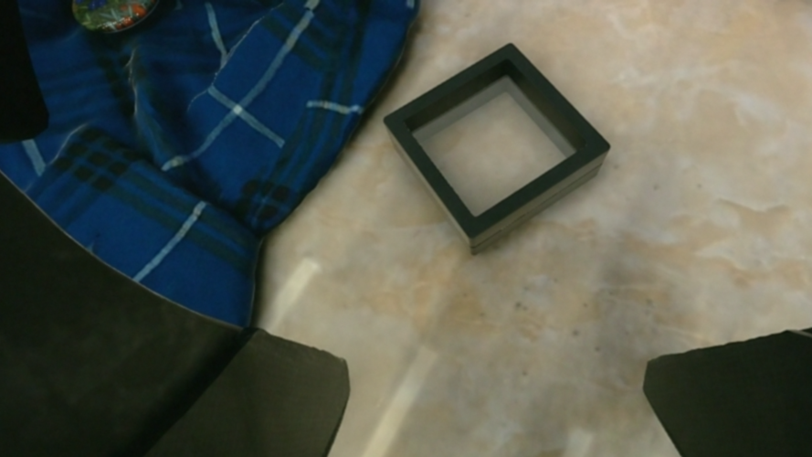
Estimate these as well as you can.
please estimate depth for the spot at pixel <764, 321>
[centimeters] Number only.
15.2
please estimate depth for the spot at pixel <68, 90>
[centimeters] Number only.
17.9
Is the spot at pixel <68, 90> sitting left or right of the fingertips?
left
lateral delta fingertips to the spot at pixel <764, 321>
[centimeters] Number only. Positive means right.
10.9
Compute the up-down displacement of the spot at pixel <68, 90> from the gripper's pointing axis in the gripper frame. [centimeters] Number only. Positive means down.
-7.2
